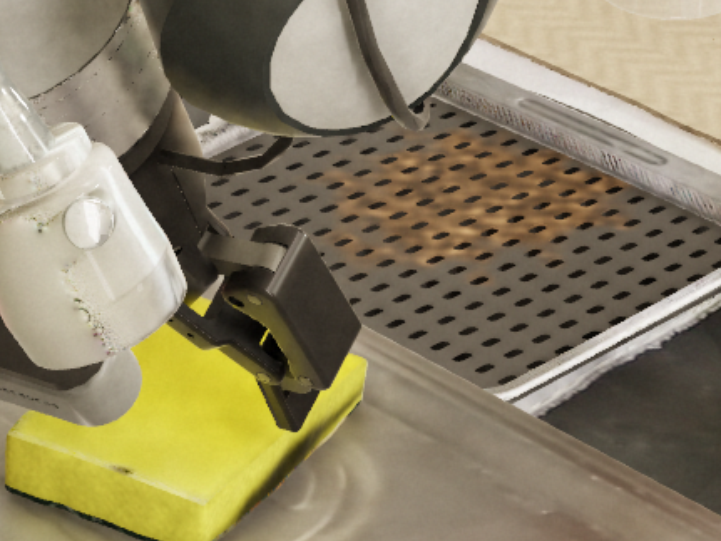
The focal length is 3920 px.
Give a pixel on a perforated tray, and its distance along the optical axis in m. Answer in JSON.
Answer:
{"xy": [671, 185], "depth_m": 1.823}

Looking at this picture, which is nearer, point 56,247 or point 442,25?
point 56,247

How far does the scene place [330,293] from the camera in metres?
1.285

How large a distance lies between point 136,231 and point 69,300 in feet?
0.084

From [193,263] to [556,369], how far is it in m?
0.424

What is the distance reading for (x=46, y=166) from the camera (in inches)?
39.56

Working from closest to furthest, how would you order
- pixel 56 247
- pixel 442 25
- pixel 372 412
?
pixel 56 247
pixel 442 25
pixel 372 412

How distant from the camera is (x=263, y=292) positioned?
49.49 inches

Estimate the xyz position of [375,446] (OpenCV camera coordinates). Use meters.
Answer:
(0.005, 0.064, 1.418)

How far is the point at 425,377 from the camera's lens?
1448mm

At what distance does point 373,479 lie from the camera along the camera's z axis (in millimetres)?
1400

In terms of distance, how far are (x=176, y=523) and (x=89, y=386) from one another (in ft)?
0.564

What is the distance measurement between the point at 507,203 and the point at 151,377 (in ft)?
1.456

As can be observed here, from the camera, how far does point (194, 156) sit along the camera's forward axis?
4.037ft

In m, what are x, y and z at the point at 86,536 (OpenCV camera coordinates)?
(-0.096, 0.093, 1.365)

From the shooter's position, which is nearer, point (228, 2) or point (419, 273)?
point (228, 2)

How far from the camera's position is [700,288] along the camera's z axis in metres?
1.732

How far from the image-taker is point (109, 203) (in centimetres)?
100.9
